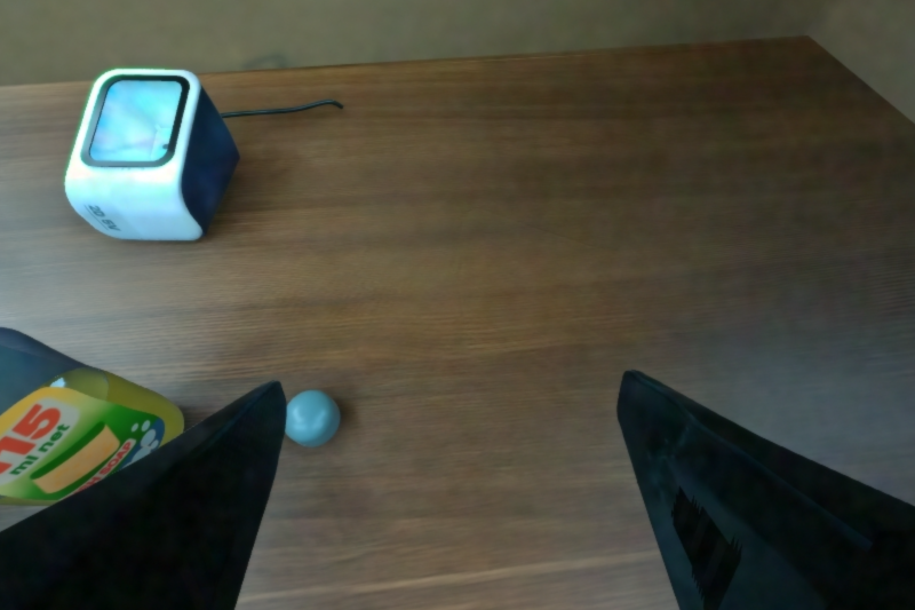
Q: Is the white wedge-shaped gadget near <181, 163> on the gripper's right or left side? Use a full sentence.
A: To bring the tool in line with the white wedge-shaped gadget near <181, 163>, nudge it left.
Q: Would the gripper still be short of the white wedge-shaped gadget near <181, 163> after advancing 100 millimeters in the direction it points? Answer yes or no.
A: yes
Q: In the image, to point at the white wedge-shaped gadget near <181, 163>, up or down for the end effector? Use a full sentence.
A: As shown by the wrist cam, the gripper reaches the white wedge-shaped gadget near <181, 163> in aim by moving up.
